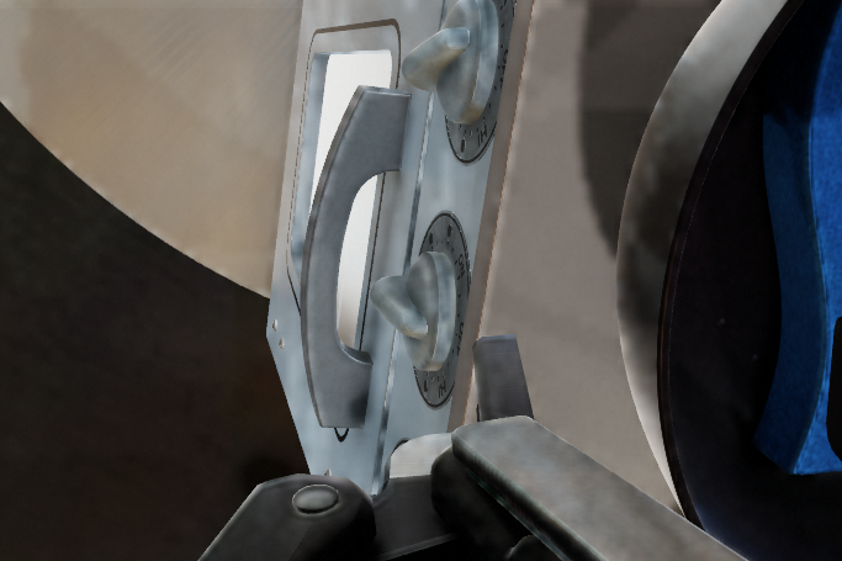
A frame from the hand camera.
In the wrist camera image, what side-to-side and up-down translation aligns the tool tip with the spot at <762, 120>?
Right: 0.038 m, up: 0.025 m.
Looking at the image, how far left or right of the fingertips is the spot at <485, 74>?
Left: 0.021 m.
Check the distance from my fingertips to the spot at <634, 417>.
0.126 m.
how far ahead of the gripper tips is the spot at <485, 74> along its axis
0.132 m.
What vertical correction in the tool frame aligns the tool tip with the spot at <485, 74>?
Up: 0.029 m.
